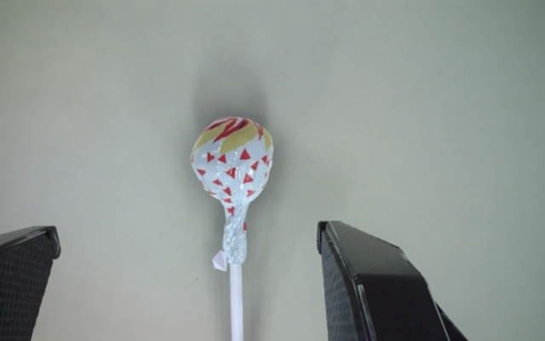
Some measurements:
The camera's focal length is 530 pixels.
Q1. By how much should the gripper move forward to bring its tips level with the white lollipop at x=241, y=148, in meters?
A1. 0.063 meters

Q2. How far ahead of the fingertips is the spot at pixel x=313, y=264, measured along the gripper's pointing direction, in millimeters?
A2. 68 millimeters

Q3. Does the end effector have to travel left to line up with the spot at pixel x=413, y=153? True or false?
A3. False

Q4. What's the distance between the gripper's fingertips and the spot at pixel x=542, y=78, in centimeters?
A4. 14.1 centimeters

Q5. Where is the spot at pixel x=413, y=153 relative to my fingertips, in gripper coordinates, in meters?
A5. Right by 0.060 meters, down by 0.028 meters and forward by 0.085 meters

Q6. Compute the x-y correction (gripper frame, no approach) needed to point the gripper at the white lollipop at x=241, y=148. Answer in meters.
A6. Right by 0.005 meters and down by 0.015 meters

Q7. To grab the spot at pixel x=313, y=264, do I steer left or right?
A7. Right

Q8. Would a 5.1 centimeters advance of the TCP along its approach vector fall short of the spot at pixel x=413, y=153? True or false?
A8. True

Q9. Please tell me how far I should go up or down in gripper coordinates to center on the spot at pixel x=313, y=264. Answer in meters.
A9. Down by 0.060 meters

